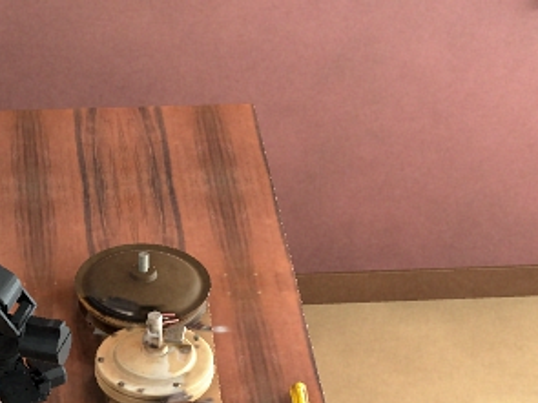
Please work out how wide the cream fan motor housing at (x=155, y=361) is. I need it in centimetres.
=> 18 centimetres
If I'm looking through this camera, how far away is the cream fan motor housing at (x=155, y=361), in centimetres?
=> 309 centimetres
